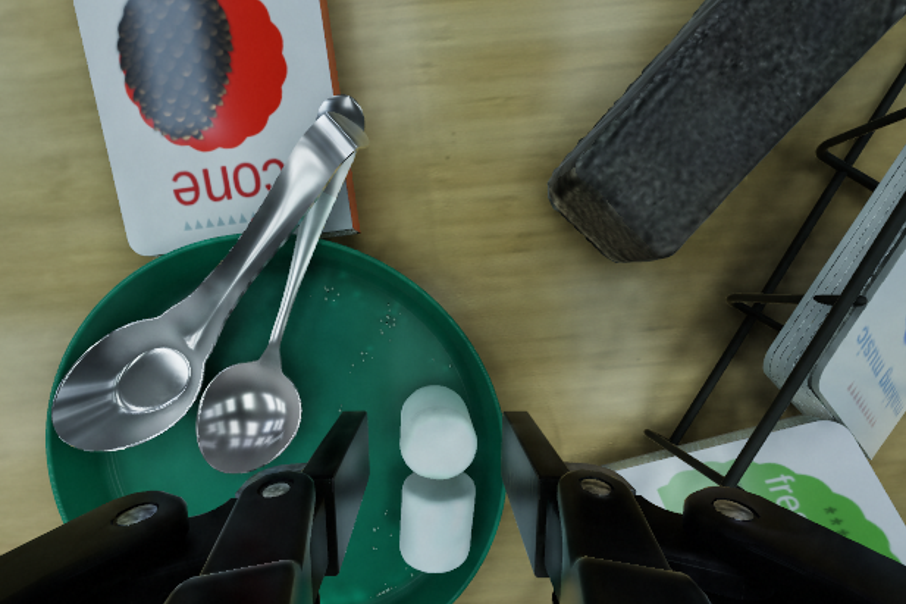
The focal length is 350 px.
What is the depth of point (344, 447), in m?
0.079
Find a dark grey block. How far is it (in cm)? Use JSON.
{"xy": [693, 128], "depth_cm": 11.6}
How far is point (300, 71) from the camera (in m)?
0.130
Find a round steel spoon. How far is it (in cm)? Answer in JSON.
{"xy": [240, 404], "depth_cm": 15.2}
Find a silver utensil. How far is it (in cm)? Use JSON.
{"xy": [107, 388], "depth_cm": 14.5}
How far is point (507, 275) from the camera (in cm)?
15.2
